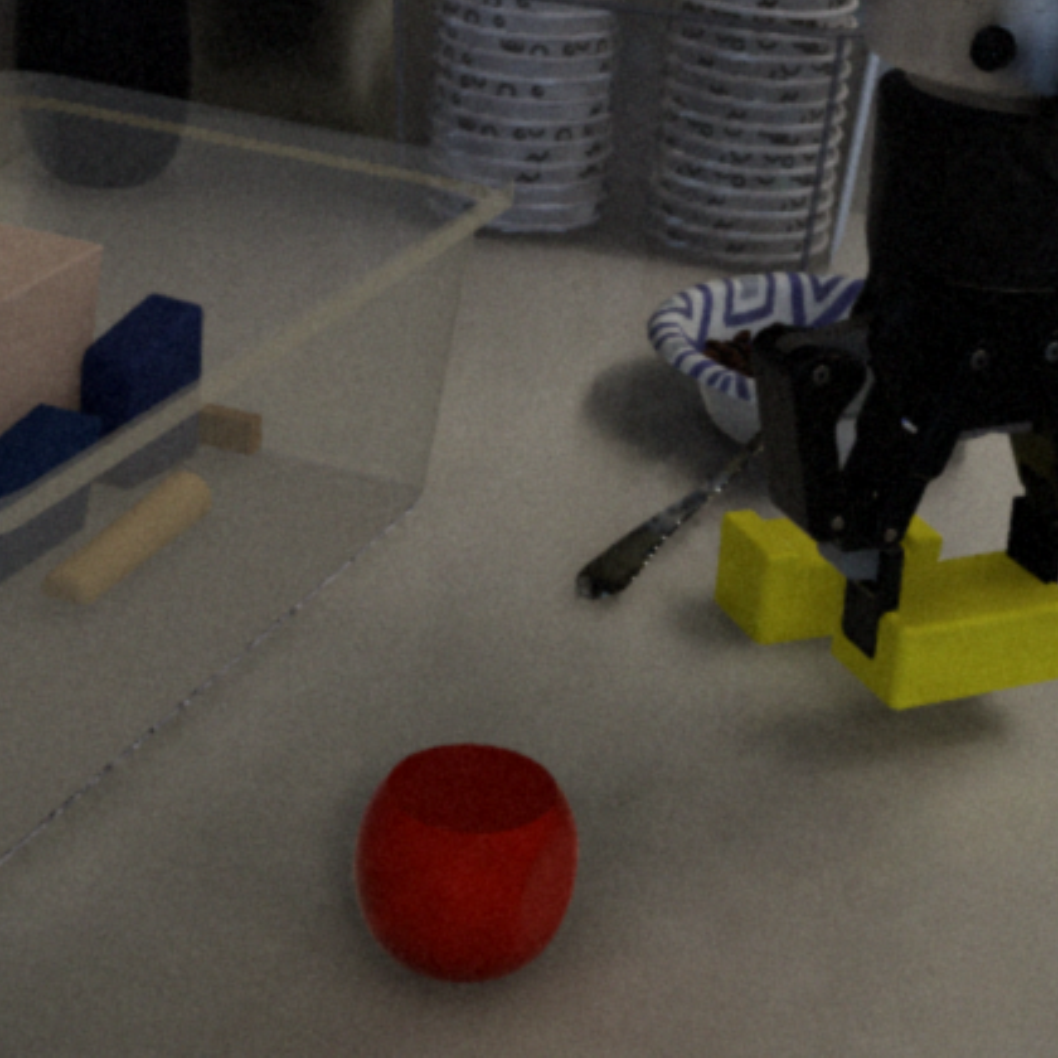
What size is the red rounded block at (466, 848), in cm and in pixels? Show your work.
Actual span ~ 6.0 cm
Endpoints: (466, 743), (466, 981)
Span in the image = 981 - 743 = 238 px
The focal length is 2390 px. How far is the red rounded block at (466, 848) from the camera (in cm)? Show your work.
Distance from the camera = focal length * actual span / span in the image = 2390 * 6.0 / 238 = 60.3 cm
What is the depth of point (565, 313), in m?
1.034
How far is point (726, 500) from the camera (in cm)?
87.2
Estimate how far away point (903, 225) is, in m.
0.656
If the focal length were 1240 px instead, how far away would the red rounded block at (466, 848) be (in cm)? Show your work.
Distance from the camera = focal length * actual span / span in the image = 1240 * 6.0 / 238 = 31.3 cm
